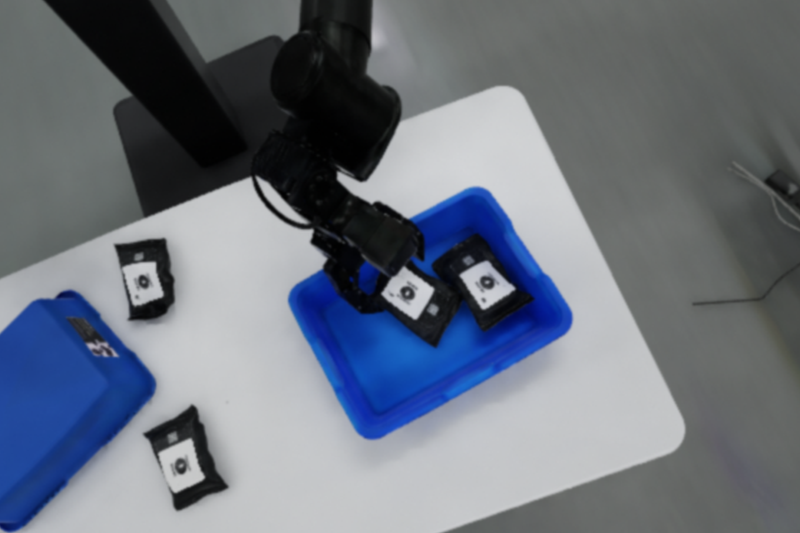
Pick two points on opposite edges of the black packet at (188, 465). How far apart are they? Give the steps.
True size ≈ 12.3 cm
Opposite edges: (169, 419), (202, 497)
Size in the image = sqrt((202 - 169)^2 + (497 - 419)^2) = 85 px
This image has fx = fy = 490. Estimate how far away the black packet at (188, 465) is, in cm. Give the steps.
Depth = focal length * true size / size in the image = 490 * 12.3 / 85 = 70.9 cm
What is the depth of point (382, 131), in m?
0.513
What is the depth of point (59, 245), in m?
1.720
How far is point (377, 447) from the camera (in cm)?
71.0
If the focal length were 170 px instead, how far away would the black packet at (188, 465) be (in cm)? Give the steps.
Depth = focal length * true size / size in the image = 170 * 12.3 / 85 = 24.6 cm
